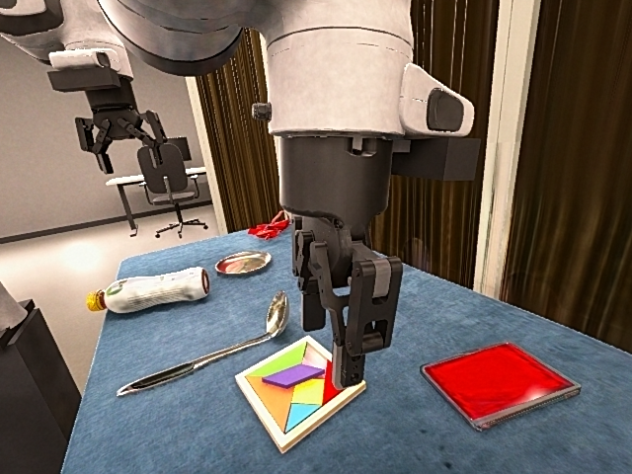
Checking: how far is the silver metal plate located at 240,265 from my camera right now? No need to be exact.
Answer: I'd estimate 0.72 m.
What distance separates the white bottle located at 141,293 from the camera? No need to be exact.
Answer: Its depth is about 0.54 m.
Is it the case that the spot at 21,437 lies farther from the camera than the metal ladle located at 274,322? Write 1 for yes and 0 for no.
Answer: 1
